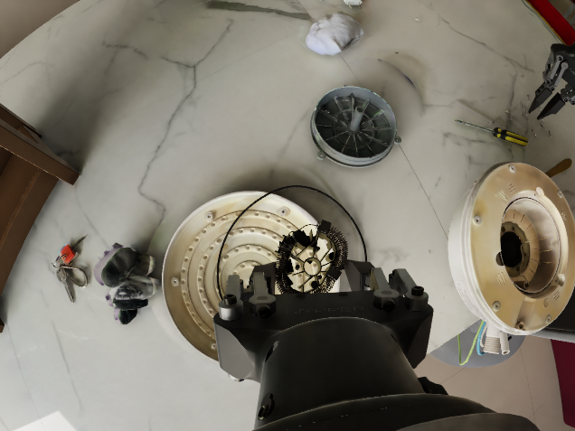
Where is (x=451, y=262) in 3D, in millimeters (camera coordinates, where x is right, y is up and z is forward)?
(173, -50, 279)

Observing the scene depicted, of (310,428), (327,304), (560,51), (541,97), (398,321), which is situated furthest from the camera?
(541,97)

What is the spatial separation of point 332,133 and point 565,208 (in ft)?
1.038

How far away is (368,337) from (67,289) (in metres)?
0.420

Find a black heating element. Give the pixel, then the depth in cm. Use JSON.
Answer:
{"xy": [282, 273], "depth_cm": 21.2}

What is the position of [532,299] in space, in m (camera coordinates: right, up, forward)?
(0.249, -0.085, 0.221)

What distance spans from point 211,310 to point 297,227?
0.452 feet

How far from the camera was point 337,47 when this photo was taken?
0.377 metres

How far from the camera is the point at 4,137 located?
0.714 ft

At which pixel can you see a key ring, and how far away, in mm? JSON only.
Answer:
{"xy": [69, 255], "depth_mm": 332}

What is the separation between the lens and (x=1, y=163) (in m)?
0.342

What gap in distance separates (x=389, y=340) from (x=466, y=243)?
0.220 meters

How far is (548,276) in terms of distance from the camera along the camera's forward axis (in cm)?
24.2

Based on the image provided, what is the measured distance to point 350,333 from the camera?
3.00 inches

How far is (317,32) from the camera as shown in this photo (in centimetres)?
38.0

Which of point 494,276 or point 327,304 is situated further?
point 494,276

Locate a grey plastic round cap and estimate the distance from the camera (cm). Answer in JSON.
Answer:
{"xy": [347, 130], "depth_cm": 36.6}

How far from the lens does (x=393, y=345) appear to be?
0.077 meters

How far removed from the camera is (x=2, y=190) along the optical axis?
34.3 cm

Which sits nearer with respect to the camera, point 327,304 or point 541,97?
point 327,304
